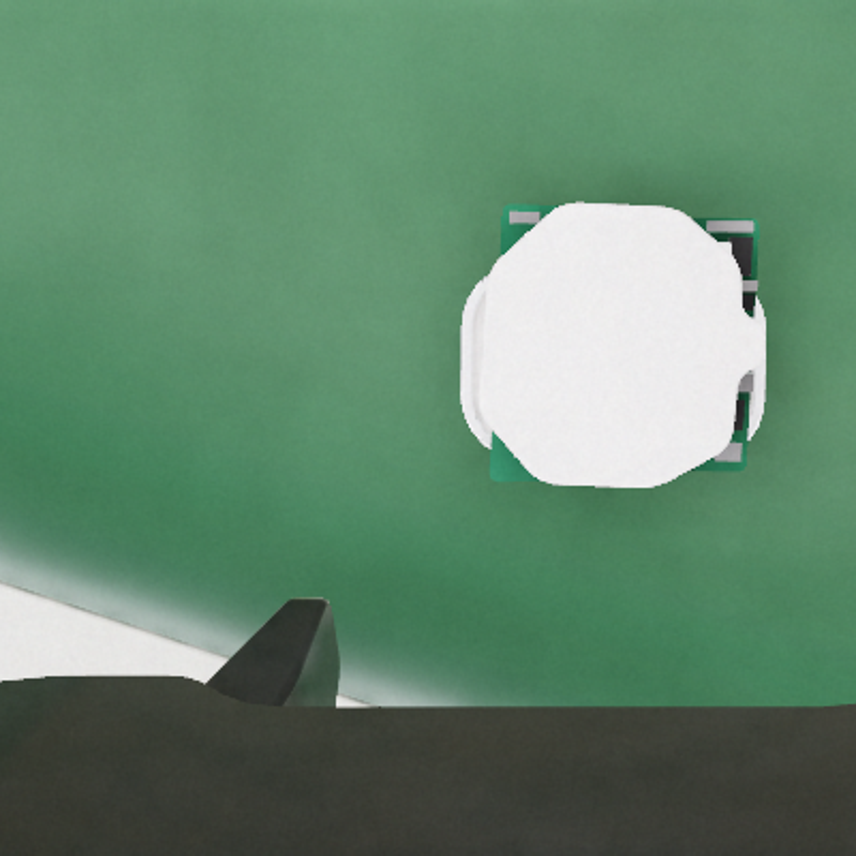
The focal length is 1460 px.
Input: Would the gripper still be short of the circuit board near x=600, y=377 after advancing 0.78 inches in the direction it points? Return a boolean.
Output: True
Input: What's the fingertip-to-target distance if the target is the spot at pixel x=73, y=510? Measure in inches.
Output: 5 inches.
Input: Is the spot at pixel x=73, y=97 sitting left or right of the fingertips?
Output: Left.
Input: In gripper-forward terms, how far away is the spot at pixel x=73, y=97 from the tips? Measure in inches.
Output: 5 inches.
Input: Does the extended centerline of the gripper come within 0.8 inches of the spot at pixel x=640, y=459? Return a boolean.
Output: True
